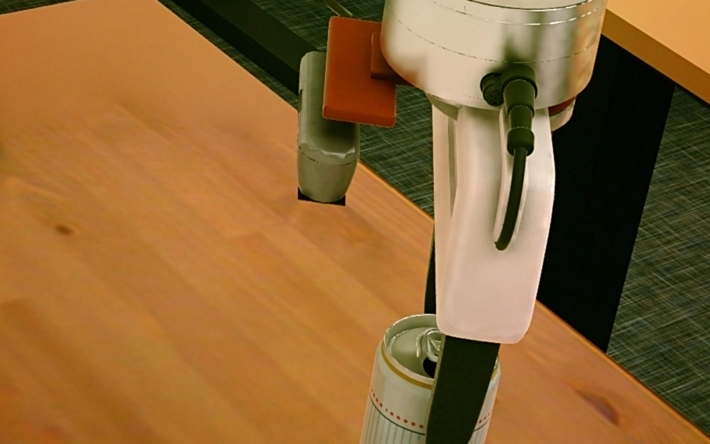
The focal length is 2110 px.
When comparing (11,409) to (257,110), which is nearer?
(11,409)

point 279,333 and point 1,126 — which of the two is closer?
point 279,333

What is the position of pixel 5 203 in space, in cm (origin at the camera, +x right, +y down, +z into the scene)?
(-20.9, -1.1, 126.0)

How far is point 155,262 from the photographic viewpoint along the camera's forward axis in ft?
4.036

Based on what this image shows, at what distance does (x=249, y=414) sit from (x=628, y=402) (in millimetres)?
218

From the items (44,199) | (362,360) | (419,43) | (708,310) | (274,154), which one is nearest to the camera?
(419,43)

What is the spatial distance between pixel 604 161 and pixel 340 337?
1.980ft

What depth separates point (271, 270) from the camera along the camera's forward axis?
4.070 ft

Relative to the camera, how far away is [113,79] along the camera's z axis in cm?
140.7

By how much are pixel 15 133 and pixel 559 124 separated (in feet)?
1.817

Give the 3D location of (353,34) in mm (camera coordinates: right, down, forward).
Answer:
(-1, -79, 887)

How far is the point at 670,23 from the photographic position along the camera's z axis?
150.6cm

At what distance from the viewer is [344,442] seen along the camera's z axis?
111.3 cm

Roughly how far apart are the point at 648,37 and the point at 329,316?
39.7 centimetres

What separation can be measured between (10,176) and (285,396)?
0.257 meters

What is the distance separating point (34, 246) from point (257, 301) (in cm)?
13.5

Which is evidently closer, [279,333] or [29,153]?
[279,333]

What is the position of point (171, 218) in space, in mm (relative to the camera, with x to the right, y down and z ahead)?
(-111, -2, 1273)

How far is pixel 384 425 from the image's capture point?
94.5 centimetres

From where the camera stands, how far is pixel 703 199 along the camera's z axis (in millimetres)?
2899

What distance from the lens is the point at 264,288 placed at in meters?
1.224

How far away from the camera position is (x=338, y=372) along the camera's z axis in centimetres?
116.5

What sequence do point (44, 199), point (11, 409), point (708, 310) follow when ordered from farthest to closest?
point (708, 310) → point (44, 199) → point (11, 409)
